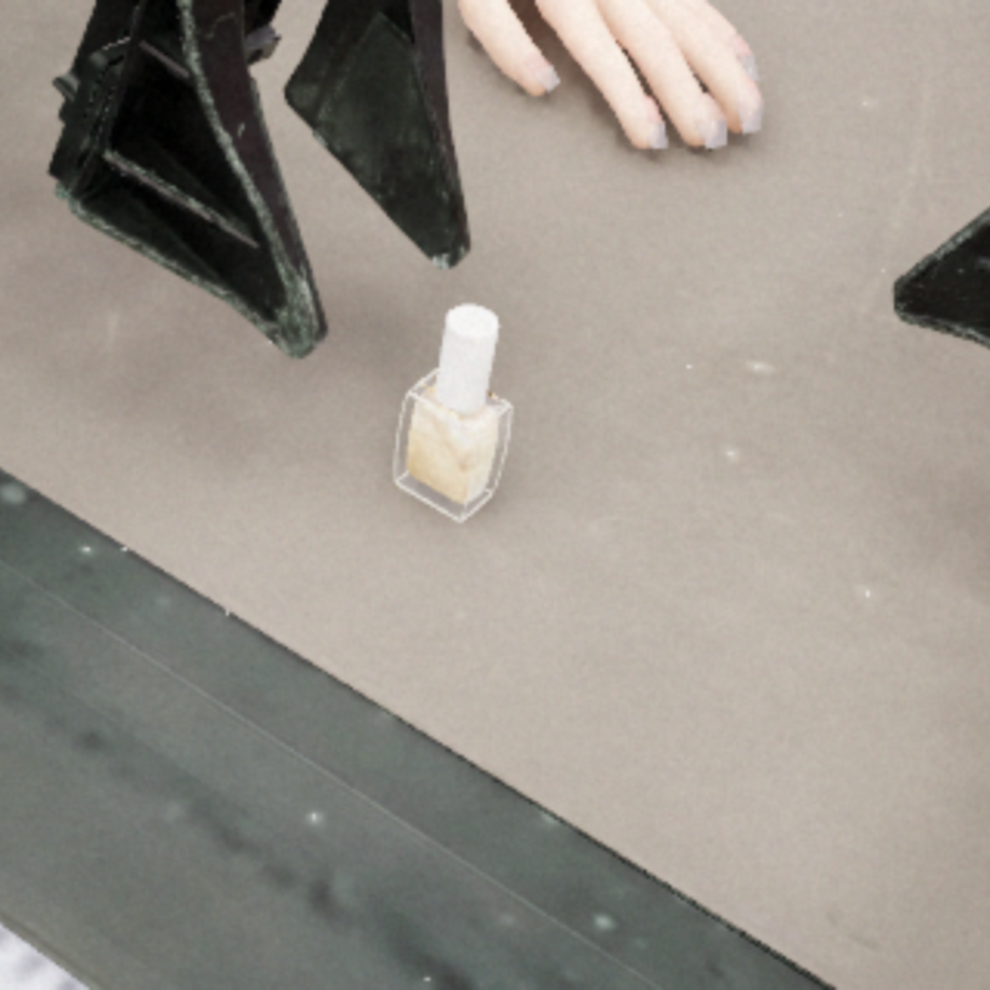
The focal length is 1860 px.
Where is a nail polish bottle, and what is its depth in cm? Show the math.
Pixel: (468, 450)
Opposite edges: (399, 424), (501, 468)
Apparent size = sqrt((501 - 399)^2 + (468 - 424)^2) = 111 px
True size: about 3.4 cm
Depth = focal length * true size / apparent size = 1860 * 3.4 / 111 = 57.0 cm
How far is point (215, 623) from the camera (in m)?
0.517
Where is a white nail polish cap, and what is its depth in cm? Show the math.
Pixel: (465, 338)
Opposite edges: (458, 411), (474, 306)
Apparent size = sqrt((474 - 458)^2 + (411 - 306)^2) = 106 px
True size: about 3.1 cm
Depth = focal length * true size / apparent size = 1860 * 3.1 / 106 = 54.4 cm
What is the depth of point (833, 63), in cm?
81.1
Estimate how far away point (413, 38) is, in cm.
52.9
